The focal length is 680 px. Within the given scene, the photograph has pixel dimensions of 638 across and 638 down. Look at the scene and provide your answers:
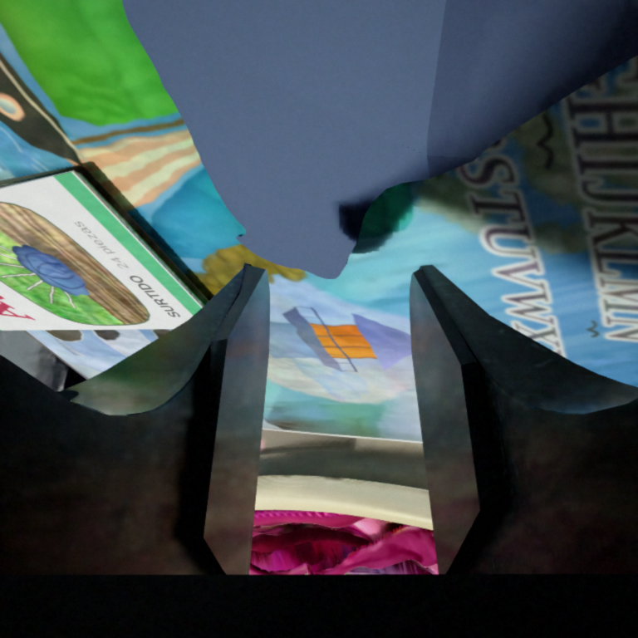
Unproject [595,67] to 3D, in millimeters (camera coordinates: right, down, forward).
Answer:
(44, -40, 109)

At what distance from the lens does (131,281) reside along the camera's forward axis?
25.2 centimetres

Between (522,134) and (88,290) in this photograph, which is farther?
(88,290)

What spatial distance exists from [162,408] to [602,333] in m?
0.172

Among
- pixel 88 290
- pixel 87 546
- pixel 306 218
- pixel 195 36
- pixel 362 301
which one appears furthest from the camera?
pixel 88 290

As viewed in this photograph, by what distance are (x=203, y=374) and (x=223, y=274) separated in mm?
150

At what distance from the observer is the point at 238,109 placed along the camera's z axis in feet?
0.508

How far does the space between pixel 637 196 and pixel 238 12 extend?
10.1cm

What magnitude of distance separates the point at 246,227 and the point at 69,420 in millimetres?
163

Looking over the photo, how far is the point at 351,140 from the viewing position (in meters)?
0.137

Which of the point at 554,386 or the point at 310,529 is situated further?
the point at 310,529

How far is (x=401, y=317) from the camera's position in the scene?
23.4 cm

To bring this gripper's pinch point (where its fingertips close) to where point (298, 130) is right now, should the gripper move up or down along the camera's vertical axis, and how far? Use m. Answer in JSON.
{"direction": "up", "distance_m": 0.028}

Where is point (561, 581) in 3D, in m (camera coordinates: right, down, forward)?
(0.011, 0.012, 0.031)

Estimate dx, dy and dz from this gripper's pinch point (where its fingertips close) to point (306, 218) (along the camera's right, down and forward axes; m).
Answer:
(-0.007, -0.014, 0.031)

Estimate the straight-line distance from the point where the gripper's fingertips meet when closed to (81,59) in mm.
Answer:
89

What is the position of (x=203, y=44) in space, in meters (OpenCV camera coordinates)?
(-0.024, -0.058, 0.143)

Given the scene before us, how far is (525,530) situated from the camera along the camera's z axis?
0.075 m

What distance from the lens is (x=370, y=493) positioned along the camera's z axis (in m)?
0.319

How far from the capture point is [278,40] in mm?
129

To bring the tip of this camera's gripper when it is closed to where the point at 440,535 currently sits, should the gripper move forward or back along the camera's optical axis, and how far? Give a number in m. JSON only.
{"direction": "back", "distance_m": 0.025}

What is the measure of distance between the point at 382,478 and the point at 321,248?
0.594 ft

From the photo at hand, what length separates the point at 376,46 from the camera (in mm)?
113

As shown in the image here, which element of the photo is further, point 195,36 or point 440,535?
point 195,36

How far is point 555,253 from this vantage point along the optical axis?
0.185m

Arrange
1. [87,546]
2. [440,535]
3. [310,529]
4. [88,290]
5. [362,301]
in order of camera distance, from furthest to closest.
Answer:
[310,529] → [88,290] → [362,301] → [440,535] → [87,546]

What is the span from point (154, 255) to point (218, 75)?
0.332ft
